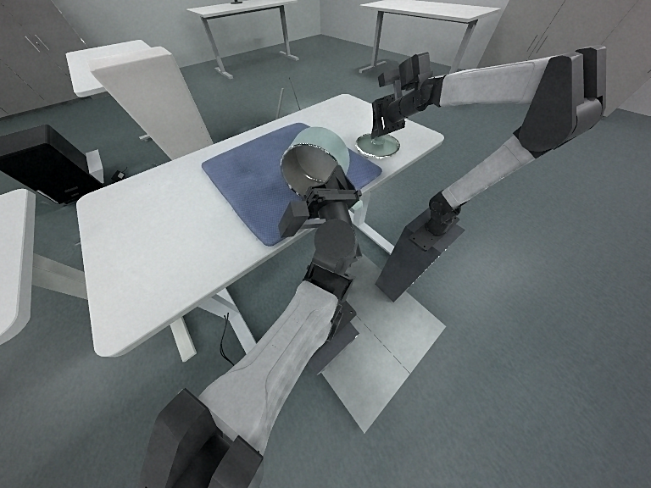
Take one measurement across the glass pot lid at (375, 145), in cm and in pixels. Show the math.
Physical size: about 16.6 cm
Endpoints: (355, 144), (399, 147)
Apparent size = sqrt((399 - 355)^2 + (147 - 144)^2) = 44 px
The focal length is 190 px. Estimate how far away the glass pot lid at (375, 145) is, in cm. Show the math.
Distance = focal length * physical size / apparent size = 190 * 16.6 / 44 = 71.7 cm
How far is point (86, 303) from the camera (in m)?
1.20
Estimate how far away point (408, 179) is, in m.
1.74
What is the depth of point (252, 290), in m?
1.21
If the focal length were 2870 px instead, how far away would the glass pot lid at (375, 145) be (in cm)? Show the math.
Distance = focal length * physical size / apparent size = 2870 * 16.6 / 44 = 1082.8 cm
